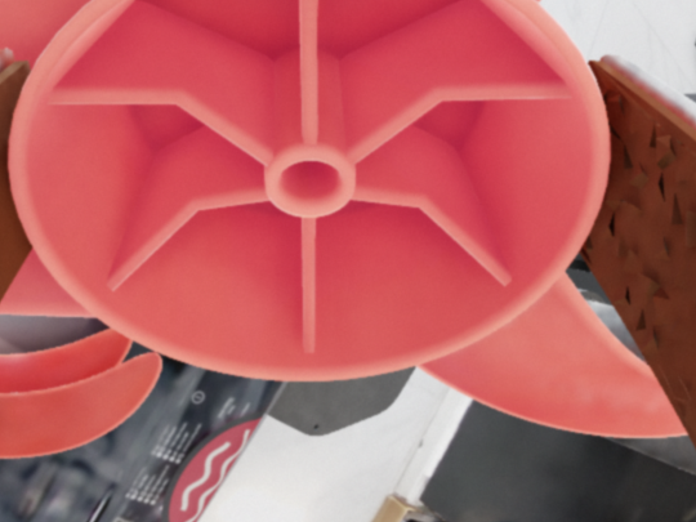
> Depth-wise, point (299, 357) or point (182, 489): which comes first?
point (299, 357)
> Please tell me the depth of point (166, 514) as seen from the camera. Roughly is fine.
46 cm
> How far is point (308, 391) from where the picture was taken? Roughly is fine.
121 cm
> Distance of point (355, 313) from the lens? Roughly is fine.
11 cm
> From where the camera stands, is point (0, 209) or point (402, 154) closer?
point (0, 209)
